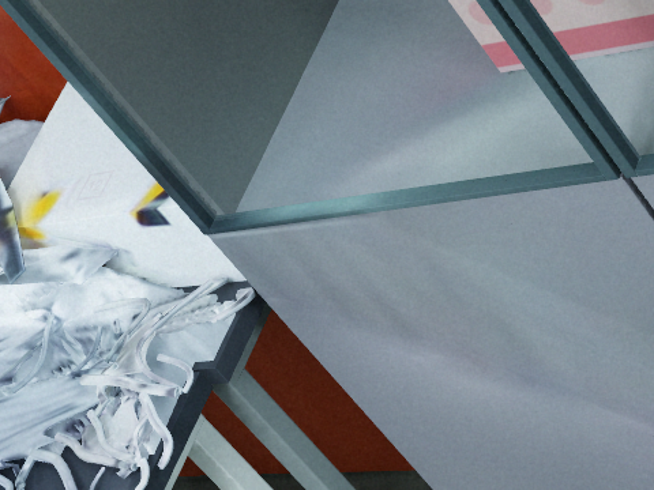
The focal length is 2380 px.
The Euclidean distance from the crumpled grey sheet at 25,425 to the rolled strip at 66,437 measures 0.05 m.
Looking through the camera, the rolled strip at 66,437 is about 2.40 m away.
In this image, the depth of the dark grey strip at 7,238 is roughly 2.49 m.
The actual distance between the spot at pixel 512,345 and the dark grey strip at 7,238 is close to 0.57 m.
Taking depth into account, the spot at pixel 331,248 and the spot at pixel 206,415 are 1.15 m apart.
